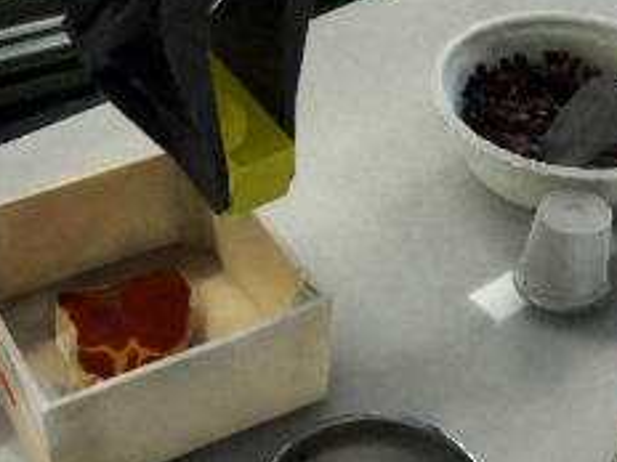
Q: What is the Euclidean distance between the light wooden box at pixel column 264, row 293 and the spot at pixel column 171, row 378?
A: Approx. 0.098 metres
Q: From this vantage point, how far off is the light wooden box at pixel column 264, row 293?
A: Approx. 0.659 metres
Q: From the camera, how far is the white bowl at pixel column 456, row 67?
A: Approx. 0.761 metres
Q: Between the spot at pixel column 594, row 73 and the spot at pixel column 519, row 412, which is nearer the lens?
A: The spot at pixel column 519, row 412
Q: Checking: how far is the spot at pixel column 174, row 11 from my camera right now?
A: Approx. 0.489 metres
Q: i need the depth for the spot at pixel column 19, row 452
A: Approx. 0.611 metres
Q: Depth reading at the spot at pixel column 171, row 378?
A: Approx. 0.574 metres
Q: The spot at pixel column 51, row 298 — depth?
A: Approx. 0.679 metres
